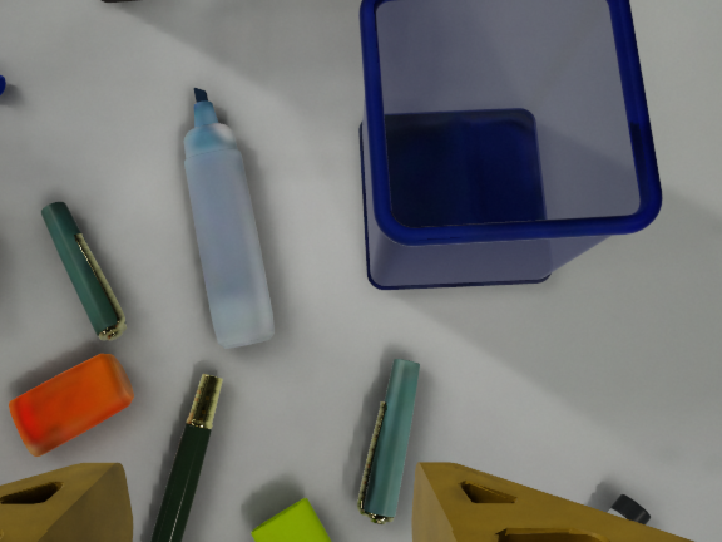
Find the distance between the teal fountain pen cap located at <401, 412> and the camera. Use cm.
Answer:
About 26.4 cm.
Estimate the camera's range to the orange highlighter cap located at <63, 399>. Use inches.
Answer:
It's roughly 10.1 in from the lens.
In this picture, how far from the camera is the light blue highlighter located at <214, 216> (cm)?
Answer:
Close to 27.5 cm.
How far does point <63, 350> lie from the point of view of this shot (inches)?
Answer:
10.8 in from the camera.
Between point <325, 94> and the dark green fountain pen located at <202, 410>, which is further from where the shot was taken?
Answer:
Point <325, 94> is the farther one.
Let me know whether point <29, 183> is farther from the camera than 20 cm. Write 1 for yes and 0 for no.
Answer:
1
